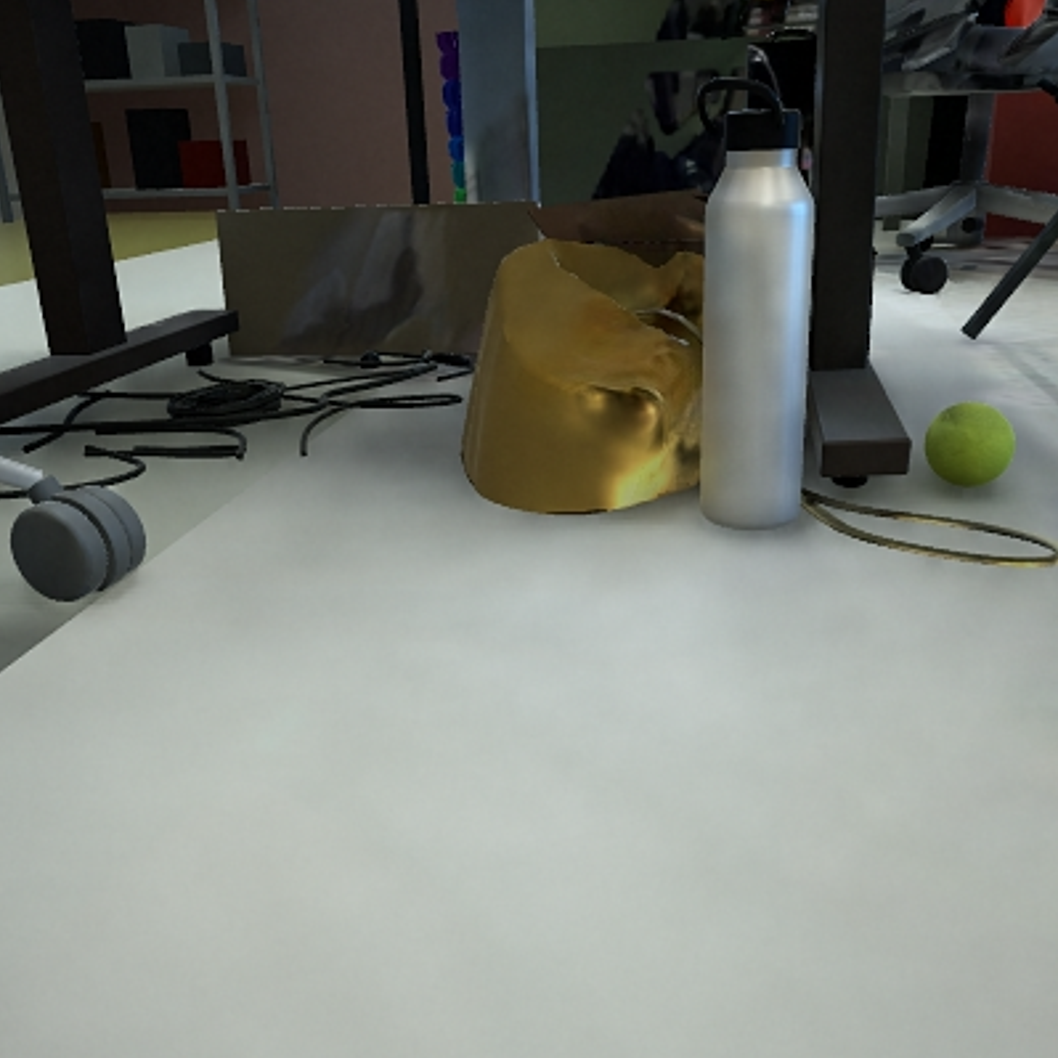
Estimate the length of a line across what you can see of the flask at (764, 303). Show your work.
Real size ≈ 7.1 cm
Edges: (703, 303), (811, 303)
Size in the image = 811 - 703 = 108 px
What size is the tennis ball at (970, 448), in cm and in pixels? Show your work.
Real size ≈ 6.3 cm
Edges: (970, 403), (970, 487)
Size in the image = 487 - 403 = 84 px
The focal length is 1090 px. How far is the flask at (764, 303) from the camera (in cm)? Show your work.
Depth = focal length × real size / size in the image = 1090 × 7.1 / 108 = 71.7 cm
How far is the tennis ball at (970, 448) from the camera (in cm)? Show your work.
Depth = focal length × real size / size in the image = 1090 × 6.3 / 84 = 81.8 cm
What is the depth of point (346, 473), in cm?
93.6
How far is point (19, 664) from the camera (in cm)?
60.7
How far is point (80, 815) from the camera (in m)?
0.467
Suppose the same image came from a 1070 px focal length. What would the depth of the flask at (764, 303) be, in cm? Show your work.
Depth = focal length × real size / size in the image = 1070 × 7.1 / 108 = 70.3 cm
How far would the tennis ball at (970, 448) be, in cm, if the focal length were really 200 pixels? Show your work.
Depth = focal length × real size / size in the image = 200 × 6.3 / 84 = 15.0 cm
